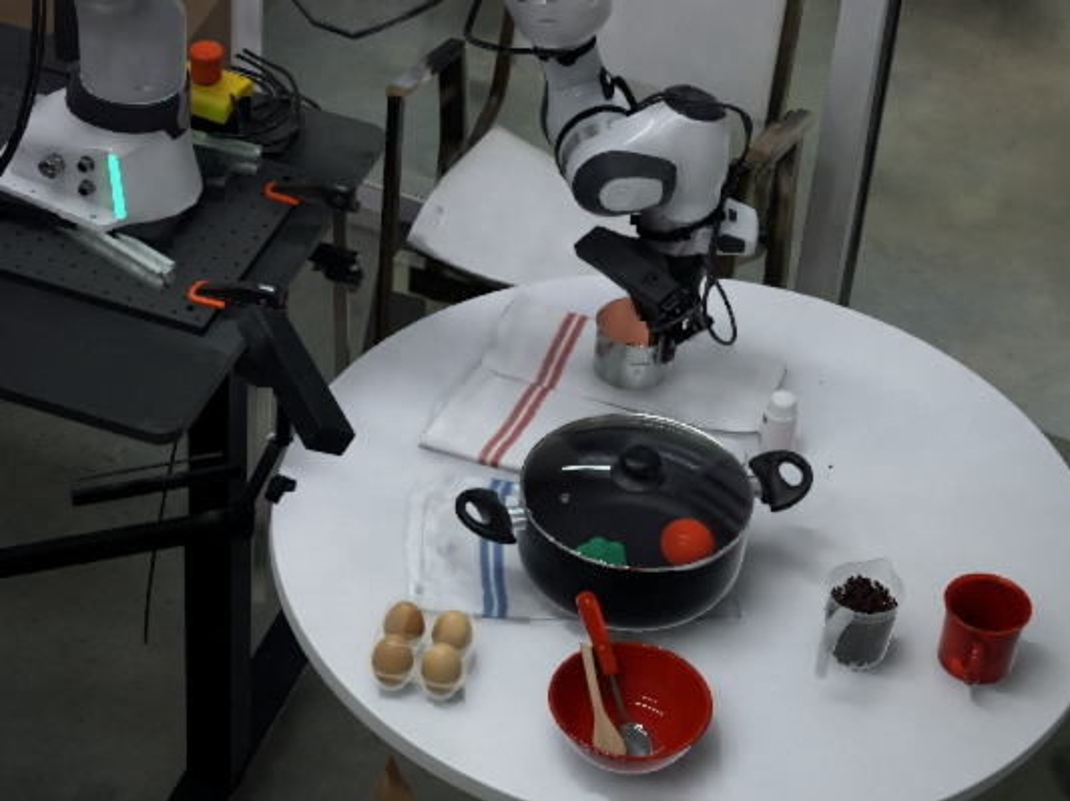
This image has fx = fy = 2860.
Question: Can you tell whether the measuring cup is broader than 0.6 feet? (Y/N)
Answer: N.

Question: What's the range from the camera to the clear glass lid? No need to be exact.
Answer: I'd say 10 feet.

